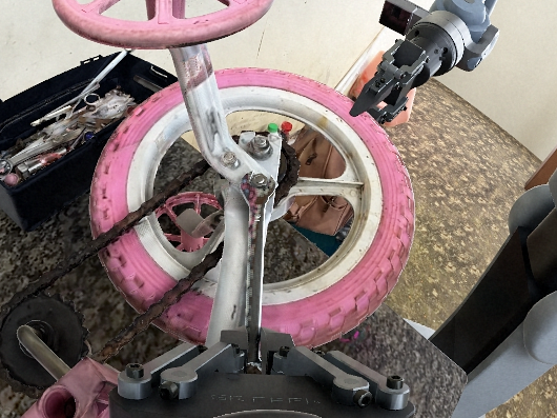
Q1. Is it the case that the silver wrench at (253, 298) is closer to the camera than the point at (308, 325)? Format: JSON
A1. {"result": true}

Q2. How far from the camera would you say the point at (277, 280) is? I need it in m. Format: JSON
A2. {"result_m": 0.520}

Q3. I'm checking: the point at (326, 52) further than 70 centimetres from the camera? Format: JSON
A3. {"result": true}

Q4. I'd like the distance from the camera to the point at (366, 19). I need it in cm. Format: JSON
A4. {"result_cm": 176.6}

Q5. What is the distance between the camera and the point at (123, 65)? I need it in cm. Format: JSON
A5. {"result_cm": 61.4}

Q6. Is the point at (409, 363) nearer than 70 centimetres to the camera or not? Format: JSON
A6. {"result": true}

